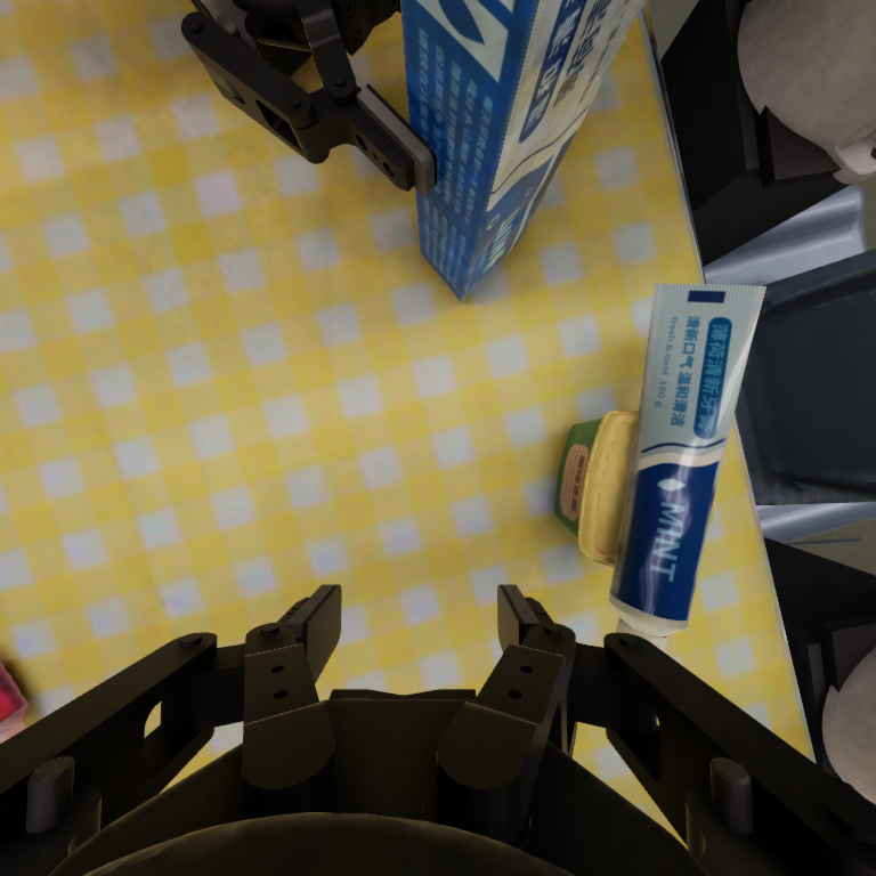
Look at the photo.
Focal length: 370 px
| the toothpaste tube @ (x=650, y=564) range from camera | 17.7 cm. |
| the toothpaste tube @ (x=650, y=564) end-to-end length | 17.9 cm. |
